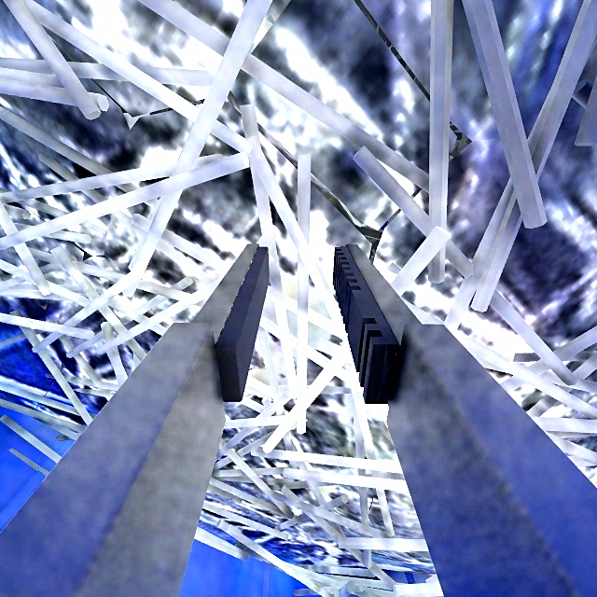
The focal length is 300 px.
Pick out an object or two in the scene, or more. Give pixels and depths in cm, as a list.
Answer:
- white tube (305, 295): 10.2 cm

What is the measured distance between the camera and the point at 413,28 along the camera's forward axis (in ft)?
0.265

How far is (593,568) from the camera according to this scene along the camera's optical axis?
0.017 m

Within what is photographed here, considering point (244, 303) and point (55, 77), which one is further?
point (55, 77)

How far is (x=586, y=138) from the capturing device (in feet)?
0.225

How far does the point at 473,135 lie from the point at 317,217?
5.4 cm

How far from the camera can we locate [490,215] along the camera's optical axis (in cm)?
10.2

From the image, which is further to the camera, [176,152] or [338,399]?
[338,399]

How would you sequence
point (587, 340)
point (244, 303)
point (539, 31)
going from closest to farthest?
point (244, 303)
point (539, 31)
point (587, 340)

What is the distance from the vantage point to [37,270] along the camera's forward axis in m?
0.140

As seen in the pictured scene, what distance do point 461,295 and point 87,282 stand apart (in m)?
0.159

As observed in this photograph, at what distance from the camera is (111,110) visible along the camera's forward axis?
10.6 cm

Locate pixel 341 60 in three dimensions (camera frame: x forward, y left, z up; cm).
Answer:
(8.5, -1.2, 6.9)

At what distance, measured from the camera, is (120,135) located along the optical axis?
110 millimetres

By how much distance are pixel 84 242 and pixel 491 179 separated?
0.169m

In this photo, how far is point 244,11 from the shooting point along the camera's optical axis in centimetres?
6.4

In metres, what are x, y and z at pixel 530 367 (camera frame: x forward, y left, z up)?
(0.109, -0.085, -0.025)

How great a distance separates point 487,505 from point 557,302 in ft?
0.422
